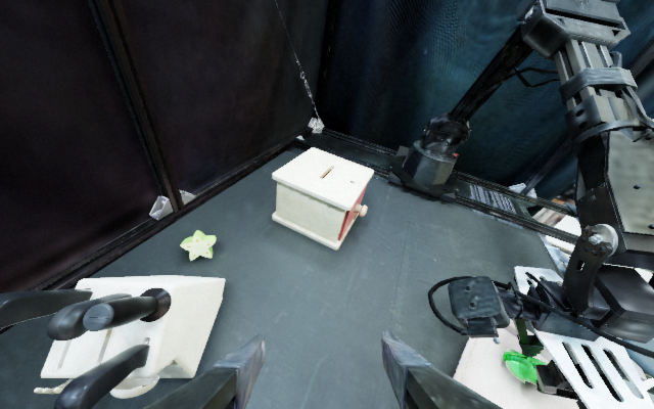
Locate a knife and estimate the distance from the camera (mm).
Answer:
(98, 381), 116 mm

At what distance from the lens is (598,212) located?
6.94 inches

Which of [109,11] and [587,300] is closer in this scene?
[587,300]

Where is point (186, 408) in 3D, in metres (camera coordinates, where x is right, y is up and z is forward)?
(-0.044, -0.064, 0.068)

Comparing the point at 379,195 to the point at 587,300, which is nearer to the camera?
the point at 587,300

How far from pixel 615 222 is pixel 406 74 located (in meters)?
0.667

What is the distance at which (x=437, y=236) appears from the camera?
1.593 ft

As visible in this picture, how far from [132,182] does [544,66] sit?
3.056ft

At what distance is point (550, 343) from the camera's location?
21.2 cm

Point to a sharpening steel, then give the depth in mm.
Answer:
[99,318], 118 mm

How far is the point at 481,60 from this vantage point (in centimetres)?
64.3

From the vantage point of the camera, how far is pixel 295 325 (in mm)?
292

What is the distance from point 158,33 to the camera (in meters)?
0.287

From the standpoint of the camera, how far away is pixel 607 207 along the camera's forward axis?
168 millimetres

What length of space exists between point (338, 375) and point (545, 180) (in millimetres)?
851

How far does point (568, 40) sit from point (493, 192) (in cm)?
55.4

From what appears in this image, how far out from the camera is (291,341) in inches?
10.90

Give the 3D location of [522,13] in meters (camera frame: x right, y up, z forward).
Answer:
(0.273, 0.266, 0.300)

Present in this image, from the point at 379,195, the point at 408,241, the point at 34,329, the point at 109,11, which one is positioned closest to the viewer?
the point at 109,11
